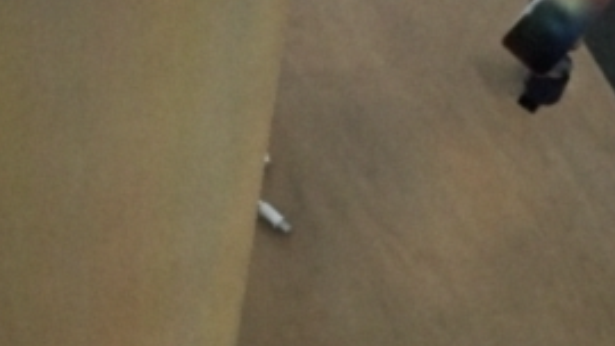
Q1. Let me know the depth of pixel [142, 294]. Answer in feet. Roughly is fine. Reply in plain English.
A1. That's 2 feet.

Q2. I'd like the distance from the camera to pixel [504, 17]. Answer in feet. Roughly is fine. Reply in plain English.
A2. The depth is 4 feet.

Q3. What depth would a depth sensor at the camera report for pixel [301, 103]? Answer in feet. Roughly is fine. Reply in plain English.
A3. Roughly 4 feet from the viewpoint.

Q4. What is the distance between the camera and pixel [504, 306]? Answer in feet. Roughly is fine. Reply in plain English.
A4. Somewhere near 4 feet.

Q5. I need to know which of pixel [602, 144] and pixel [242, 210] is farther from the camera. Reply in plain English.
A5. Pixel [602, 144], it's more distant.

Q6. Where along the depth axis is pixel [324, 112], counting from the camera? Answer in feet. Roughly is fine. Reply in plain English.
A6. It's 4 feet away.

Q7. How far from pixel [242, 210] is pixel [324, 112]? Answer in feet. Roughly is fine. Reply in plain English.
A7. I get 2 feet.

